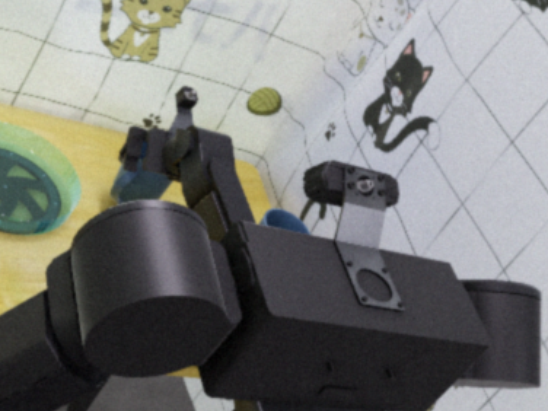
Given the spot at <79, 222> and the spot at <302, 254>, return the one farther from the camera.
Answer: the spot at <79, 222>
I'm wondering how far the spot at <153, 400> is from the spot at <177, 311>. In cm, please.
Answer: around 165.6 centimetres
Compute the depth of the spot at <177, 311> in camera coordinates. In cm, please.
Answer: around 82.1 centimetres
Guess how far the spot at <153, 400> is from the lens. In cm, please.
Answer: around 242.1 centimetres
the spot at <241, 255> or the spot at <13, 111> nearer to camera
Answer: the spot at <241, 255>
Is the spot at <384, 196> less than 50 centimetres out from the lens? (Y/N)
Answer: N
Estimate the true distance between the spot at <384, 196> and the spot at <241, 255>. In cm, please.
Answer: around 17.7 centimetres
